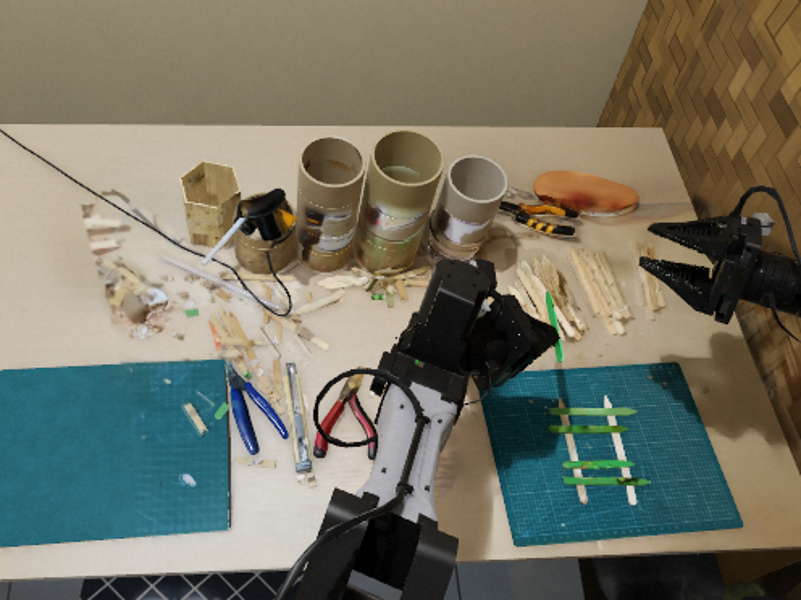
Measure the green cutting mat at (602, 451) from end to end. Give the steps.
Actual size ≈ 29.5 cm
Edges: (494, 461), (710, 443)
Size in pixels = √((710 - 494)² + (461 - 443)²) = 217 px
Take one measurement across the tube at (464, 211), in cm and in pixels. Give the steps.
Actual size ≈ 7.8 cm
Edges: (437, 201), (492, 222)
Size in pixels = √((492 - 437)² + (222 - 201)²) = 59 px
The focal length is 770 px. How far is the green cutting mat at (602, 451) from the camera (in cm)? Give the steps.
Distance from the camera = focal length × actual size / size in pixels = 770 × 29.5 / 217 = 104.7 cm
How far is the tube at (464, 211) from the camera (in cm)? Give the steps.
Distance from the camera = focal length × actual size / size in pixels = 770 × 7.8 / 59 = 101.8 cm
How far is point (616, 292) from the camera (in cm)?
114.7
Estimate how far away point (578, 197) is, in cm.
122.0
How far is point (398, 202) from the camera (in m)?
0.997
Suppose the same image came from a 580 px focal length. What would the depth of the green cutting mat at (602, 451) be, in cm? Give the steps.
Distance from the camera = focal length × actual size / size in pixels = 580 × 29.5 / 217 = 78.8 cm
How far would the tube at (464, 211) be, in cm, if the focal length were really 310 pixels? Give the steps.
Distance from the camera = focal length × actual size / size in pixels = 310 × 7.8 / 59 = 41.0 cm
